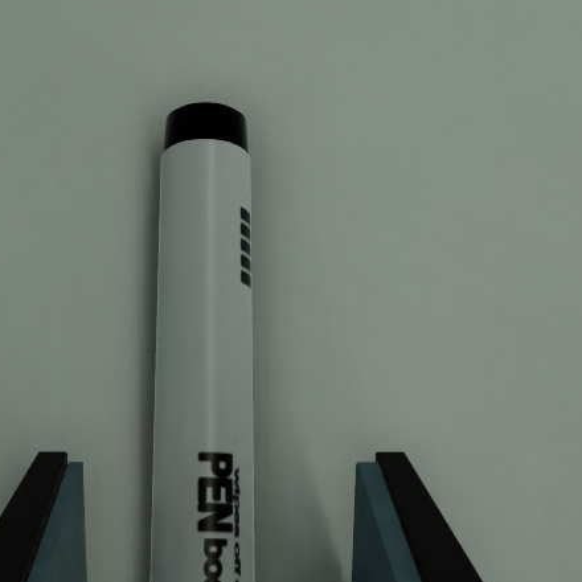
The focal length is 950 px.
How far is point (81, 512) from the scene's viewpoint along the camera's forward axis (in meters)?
0.13

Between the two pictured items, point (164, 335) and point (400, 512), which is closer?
point (400, 512)

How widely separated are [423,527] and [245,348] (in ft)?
0.17

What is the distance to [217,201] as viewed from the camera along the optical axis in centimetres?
16.4

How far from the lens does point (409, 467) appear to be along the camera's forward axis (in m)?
0.14

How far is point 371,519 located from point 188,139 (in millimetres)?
77

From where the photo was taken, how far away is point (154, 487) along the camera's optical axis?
0.503 feet

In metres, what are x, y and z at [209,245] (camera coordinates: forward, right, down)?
(0.161, -0.014, -0.008)

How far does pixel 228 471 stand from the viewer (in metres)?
0.15

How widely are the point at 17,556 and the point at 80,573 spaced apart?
1.03 inches

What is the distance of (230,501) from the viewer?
0.15 meters

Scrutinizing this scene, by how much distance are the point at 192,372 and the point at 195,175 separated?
1.39 inches

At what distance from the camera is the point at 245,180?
0.559 feet

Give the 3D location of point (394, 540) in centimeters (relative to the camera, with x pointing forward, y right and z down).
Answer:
(11.7, 1.2, 3.0)

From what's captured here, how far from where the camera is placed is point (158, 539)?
0.489 ft

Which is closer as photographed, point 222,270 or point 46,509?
point 46,509

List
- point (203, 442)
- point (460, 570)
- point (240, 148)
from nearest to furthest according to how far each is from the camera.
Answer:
point (460, 570) → point (203, 442) → point (240, 148)
